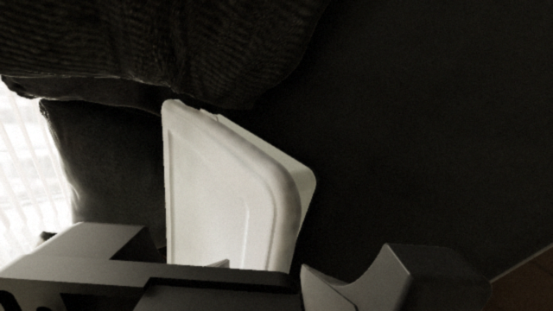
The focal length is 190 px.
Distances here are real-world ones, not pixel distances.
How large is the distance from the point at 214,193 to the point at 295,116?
18.8cm

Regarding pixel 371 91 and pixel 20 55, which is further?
pixel 20 55

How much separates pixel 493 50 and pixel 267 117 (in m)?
0.306

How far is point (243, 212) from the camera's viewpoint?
23.4 centimetres

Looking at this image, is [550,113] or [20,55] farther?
[20,55]

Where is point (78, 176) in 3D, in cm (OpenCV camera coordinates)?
(-51.0, 5.4, 48.6)

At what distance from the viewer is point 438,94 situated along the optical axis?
19.5 centimetres

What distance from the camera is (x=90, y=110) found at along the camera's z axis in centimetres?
46.6

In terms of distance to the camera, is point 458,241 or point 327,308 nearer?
point 327,308

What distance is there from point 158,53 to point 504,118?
16.05 inches

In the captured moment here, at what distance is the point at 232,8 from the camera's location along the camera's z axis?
0.239 metres

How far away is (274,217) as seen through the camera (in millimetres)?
179

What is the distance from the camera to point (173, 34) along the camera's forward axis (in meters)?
0.264

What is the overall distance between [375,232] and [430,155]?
0.124m

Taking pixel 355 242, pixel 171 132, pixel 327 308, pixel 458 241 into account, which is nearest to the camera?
pixel 327 308

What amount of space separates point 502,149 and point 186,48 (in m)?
0.383

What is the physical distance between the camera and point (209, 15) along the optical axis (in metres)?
0.249

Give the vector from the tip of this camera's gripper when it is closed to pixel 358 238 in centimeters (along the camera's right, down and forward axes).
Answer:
(12.9, 3.6, 13.3)

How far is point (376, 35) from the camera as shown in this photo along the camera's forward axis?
9.02 inches

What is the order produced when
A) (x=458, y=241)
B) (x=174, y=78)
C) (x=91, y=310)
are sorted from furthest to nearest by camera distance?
1. (x=174, y=78)
2. (x=458, y=241)
3. (x=91, y=310)

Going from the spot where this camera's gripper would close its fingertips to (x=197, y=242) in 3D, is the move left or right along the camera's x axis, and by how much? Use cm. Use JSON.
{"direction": "left", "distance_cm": 16.3}

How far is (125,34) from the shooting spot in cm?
25.2

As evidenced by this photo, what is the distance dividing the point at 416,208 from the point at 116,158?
634 millimetres

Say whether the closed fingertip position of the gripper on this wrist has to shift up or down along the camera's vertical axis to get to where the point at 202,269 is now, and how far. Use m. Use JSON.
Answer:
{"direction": "up", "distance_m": 0.063}

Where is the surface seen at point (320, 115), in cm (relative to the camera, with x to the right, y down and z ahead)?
(7.0, -6.3, 29.8)

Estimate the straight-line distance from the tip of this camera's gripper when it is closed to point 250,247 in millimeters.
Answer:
79

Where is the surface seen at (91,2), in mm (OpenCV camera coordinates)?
(-224, -185, 228)
